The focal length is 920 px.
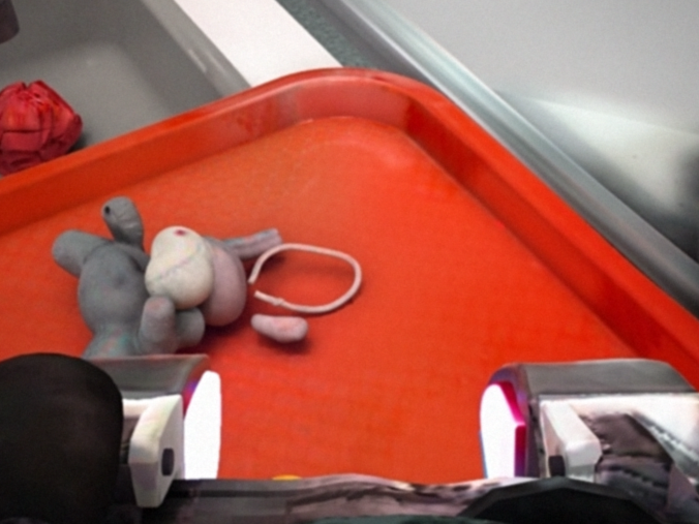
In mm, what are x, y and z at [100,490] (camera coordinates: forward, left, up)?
(89, 24, -22)

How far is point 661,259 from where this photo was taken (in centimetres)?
33.0

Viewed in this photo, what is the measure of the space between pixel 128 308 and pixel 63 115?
0.216 m

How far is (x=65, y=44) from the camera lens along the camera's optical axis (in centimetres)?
53.4

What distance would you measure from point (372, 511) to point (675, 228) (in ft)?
0.853

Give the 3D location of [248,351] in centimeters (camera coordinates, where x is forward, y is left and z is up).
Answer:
(31.7, 3.5, -3.1)

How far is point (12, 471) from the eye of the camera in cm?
8.4

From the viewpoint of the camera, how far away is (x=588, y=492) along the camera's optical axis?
108mm

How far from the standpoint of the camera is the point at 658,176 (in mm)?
367

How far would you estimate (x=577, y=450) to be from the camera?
0.386 feet

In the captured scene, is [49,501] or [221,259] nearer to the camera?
[49,501]

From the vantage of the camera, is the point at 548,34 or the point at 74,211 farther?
the point at 548,34

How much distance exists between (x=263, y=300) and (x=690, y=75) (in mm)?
226

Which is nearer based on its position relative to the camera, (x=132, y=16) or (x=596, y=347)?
(x=596, y=347)

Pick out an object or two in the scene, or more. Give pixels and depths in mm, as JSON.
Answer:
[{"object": "crumpled red ball", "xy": [28, 141], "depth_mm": 455}, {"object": "grey plush toy", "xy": [196, 273], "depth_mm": 291}]

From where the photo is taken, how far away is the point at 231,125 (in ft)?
1.274

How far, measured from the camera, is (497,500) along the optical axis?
10.8 centimetres

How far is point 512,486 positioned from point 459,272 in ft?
0.764
